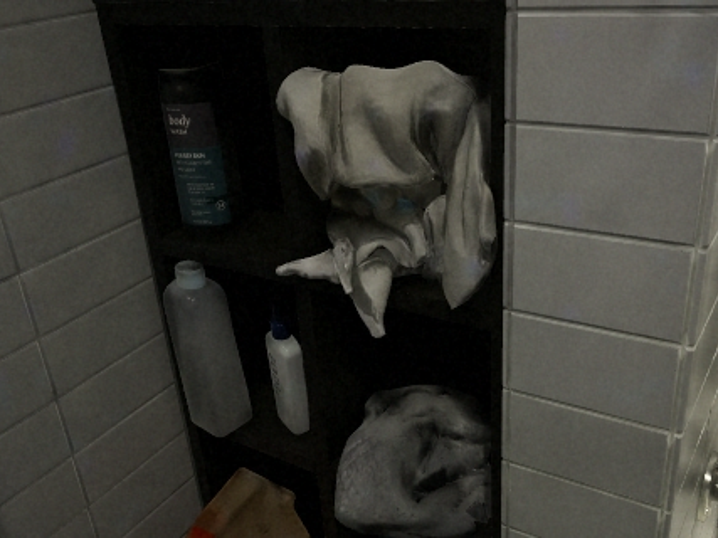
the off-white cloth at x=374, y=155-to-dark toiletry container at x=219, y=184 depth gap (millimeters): 202
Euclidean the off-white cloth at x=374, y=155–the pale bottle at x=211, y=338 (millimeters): 344
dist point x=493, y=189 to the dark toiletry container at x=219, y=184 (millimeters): 339
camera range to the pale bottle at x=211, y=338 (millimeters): 845
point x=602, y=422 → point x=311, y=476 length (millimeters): 694
